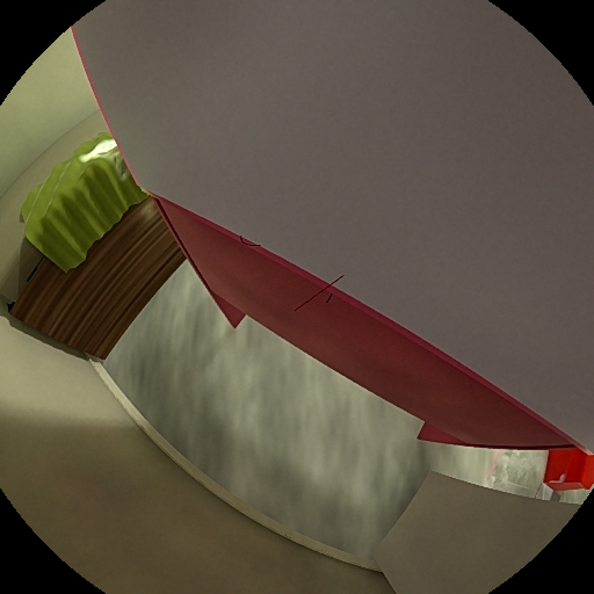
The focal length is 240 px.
<question>camera to the point at 121,214 distance pls</question>
<answer>Approx. 63.6 centimetres.</answer>
<question>does the point at 226,313 sit closer to the lens than the point at 73,201 does
(yes/no)</question>
<answer>No.</answer>
<question>If you stretched a string from the green wavy slab seen at 66,233 straight to the point at 121,214, how long would it be?</question>
<answer>Approx. 20.6 centimetres.</answer>
<question>Depth estimate for the green wavy slab seen at 66,233, please.</question>
<answer>Approx. 48.0 centimetres.</answer>
<question>Is the point at 513,411 or is the point at 492,430 the farther one from the camera?</question>
<answer>The point at 492,430.</answer>
<question>What is the true 3D distance from the point at 321,335 to the point at 229,505?</question>
<answer>Approx. 71.3 centimetres.</answer>
